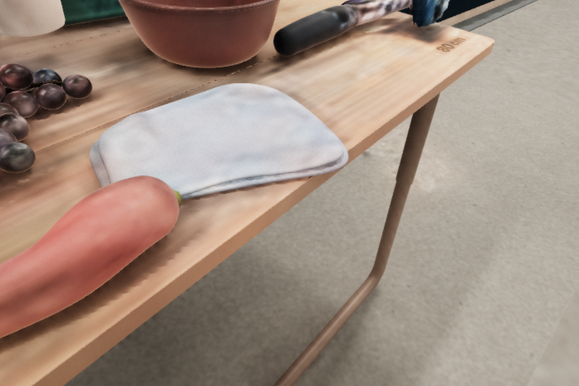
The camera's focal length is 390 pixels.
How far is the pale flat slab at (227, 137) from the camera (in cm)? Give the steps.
True size ≈ 15.0 cm
Edges: (90, 162), (320, 121)
Size in pixels = √((320 - 90)² + (162 - 121)²) = 234 px
Distance from the camera = focal length · true size / size in pixels = 390 · 15.0 / 234 = 25.0 cm
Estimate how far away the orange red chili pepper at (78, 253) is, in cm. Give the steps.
True size ≈ 3.2 cm
Edges: (54, 223), (102, 284)
Size in pixels = √((102 - 54)² + (284 - 223)²) = 78 px
Distance from the camera = focal length · true size / size in pixels = 390 · 3.2 / 78 = 16.0 cm
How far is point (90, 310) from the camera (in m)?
0.169
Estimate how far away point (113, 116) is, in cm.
28.4
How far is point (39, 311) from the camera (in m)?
0.154
